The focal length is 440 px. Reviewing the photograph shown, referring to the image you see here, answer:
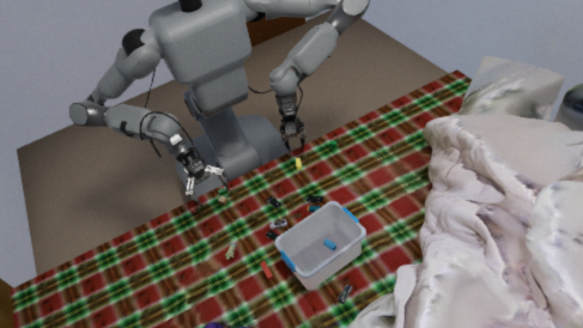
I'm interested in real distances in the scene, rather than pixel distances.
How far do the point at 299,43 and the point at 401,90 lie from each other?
1408mm

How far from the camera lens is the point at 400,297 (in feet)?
3.440

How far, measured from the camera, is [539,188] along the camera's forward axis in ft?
3.766

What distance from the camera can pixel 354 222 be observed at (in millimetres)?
1407

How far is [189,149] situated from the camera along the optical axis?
141.6 cm

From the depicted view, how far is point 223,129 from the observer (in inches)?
81.78

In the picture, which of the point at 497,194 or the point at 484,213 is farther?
the point at 497,194

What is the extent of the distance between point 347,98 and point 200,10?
1.533 meters

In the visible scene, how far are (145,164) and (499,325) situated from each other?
7.250 feet

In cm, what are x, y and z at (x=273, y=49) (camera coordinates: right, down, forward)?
(-14.0, -84.9, 327.4)

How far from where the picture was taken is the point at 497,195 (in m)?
1.267

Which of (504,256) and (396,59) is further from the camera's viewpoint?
(396,59)

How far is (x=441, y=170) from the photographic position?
1.477m

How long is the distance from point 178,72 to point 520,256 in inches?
44.47

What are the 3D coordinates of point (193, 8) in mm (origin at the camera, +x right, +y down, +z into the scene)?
(-316, -494, 1395)

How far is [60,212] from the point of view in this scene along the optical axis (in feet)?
8.191

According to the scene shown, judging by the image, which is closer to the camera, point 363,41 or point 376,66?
point 376,66
